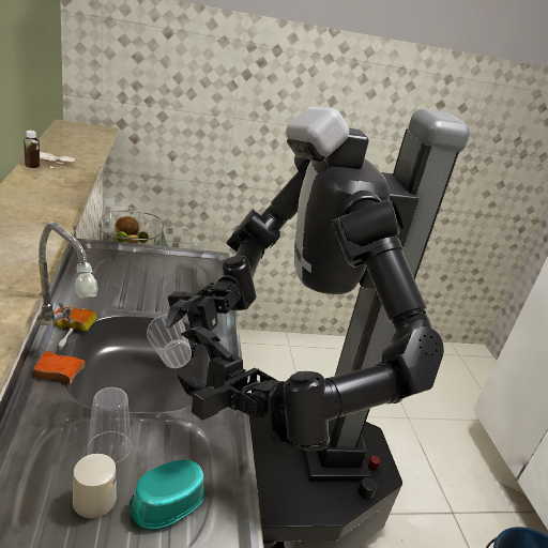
Input: Tell which is farther away: point (359, 60) or the orange sponge at pixel (42, 370). Use a full sentence.
Output: Of point (359, 60) and the orange sponge at pixel (42, 370), the one sitting further away is point (359, 60).
Input: Depth to the ribbed glass at pixel (174, 353), please. (Unit: meters) Use a full sentence.
Output: The depth of the ribbed glass at pixel (174, 353) is 1.13 meters.
Input: how much behind the teal plastic tub at pixel (169, 497) is point (402, 150)
(Unit: meters) Use a full sentence.
Output: The front-to-back separation from the teal plastic tub at pixel (169, 497) back to point (402, 150) is 0.45 meters.
Input: In this picture, how far from the camera is point (212, 131), in meters? Use a full sentence.
Output: Point (212, 131) appears at a camera distance of 2.37 meters.
Input: Please tell me the depth of the tap at pixel (84, 290) as seen from the camera. (Unit: meters) Use a full sentence.
Output: The tap at pixel (84, 290) lies at roughly 0.95 meters from the camera.
Input: Estimate how far the orange sponge at pixel (42, 370) lies from the tap at pixel (84, 290) in the physical scene. (Unit: meters) Use a full sentence.
Output: As the crow flies, the tap at pixel (84, 290) to the orange sponge at pixel (42, 370) is 0.38 meters.
Input: Please report the distance between the lens and the brown medicine bottle at pixel (31, 162). (Unit: meters) Use a full sentence.
Output: The depth of the brown medicine bottle at pixel (31, 162) is 1.74 meters.
